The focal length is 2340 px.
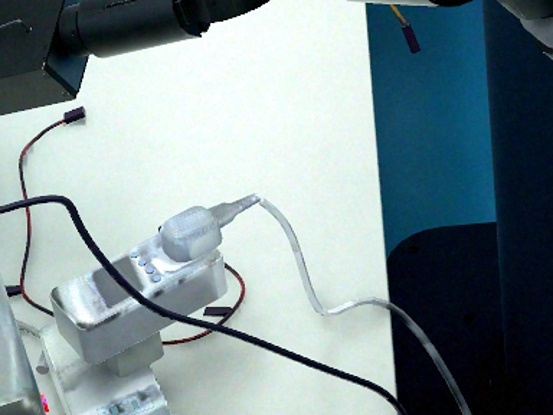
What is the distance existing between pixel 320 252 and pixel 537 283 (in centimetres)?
46.3

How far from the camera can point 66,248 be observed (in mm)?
1830

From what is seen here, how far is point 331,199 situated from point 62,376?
0.286 metres

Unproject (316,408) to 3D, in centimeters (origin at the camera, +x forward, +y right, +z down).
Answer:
(167.4, 2.8, 14.4)

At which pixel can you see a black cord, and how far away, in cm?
[385, 392], 162.0 cm

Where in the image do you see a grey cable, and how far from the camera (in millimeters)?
(464, 405), 1788 millimeters

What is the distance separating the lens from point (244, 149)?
6.216ft

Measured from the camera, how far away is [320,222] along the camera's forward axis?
1819 millimetres

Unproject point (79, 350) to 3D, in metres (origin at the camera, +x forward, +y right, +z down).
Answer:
(1.626, -0.137, 0.100)

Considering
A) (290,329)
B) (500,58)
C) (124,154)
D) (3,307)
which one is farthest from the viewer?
(500,58)

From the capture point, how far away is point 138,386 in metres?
1.657

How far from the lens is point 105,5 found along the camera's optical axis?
5.352 feet

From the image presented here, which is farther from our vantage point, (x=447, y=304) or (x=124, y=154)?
(x=447, y=304)

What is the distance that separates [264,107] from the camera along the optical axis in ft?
6.335

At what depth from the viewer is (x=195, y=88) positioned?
1.959m

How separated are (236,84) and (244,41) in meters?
0.058

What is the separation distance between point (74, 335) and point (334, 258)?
10.00 inches

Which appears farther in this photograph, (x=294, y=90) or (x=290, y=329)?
(x=294, y=90)

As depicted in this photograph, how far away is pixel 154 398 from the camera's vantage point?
164.7 centimetres
